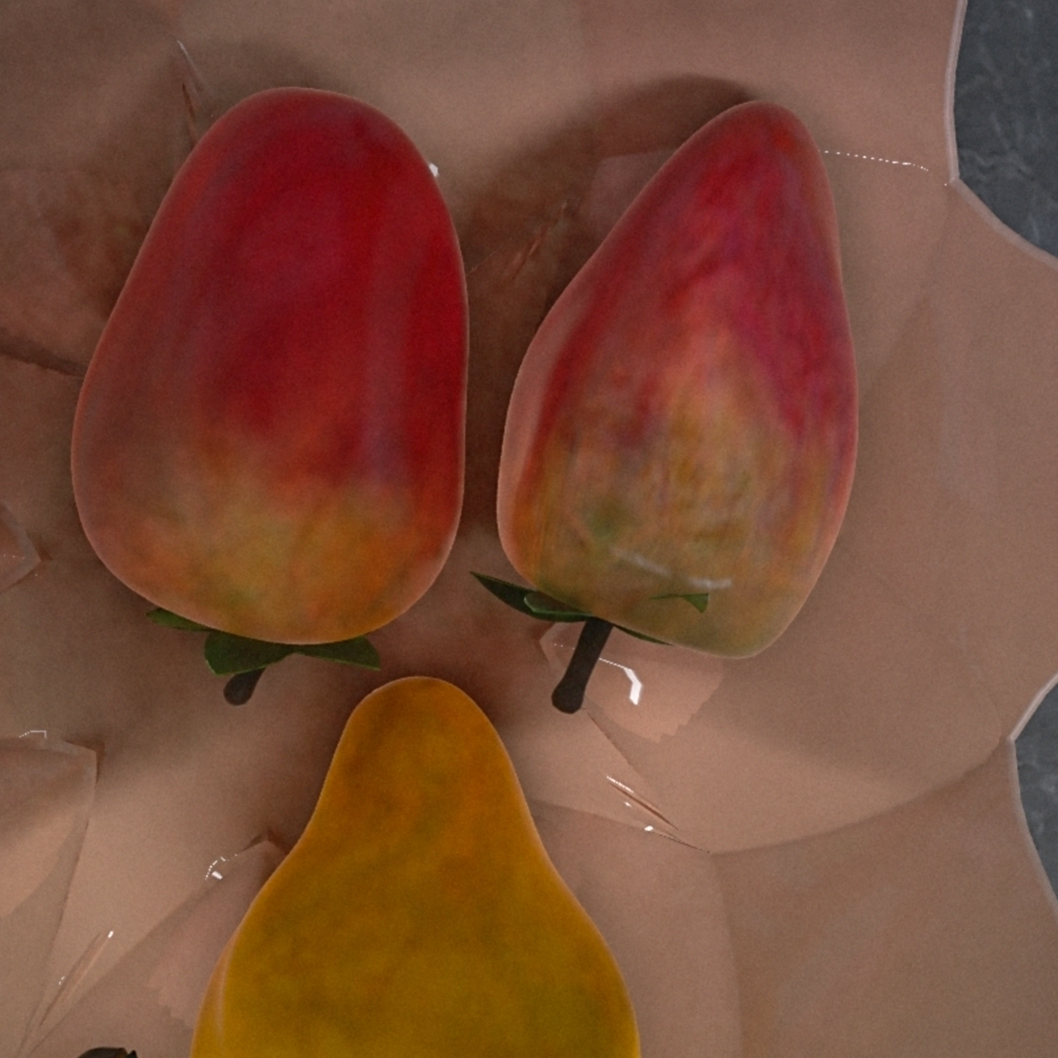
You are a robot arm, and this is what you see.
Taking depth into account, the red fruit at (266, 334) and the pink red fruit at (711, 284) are 5.2 cm apart.
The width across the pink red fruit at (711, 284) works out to 4.6 cm.
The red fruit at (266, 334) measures 4.8 cm across.
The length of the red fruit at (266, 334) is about 7.4 cm.
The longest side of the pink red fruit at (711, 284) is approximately 7.1 cm.
